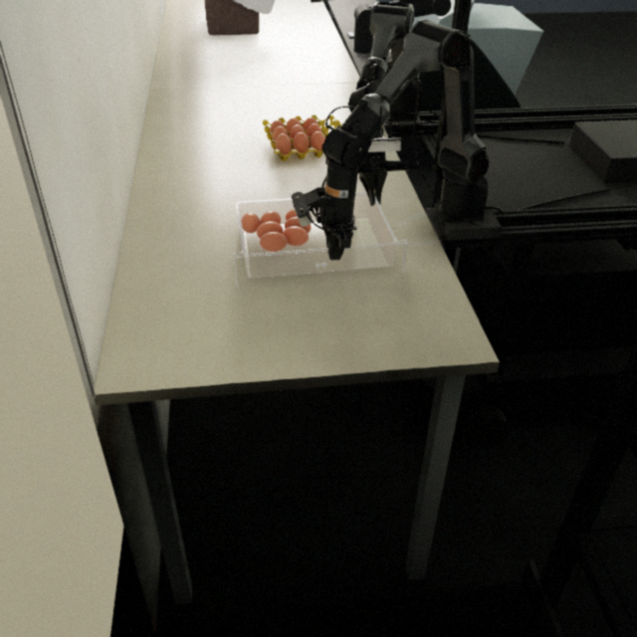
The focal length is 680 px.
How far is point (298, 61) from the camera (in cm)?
242.1
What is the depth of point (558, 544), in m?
1.47
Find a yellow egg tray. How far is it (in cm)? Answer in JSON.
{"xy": [320, 152], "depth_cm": 178.0}
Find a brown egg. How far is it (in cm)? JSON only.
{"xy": [275, 241], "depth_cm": 141.3}
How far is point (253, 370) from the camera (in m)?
1.16
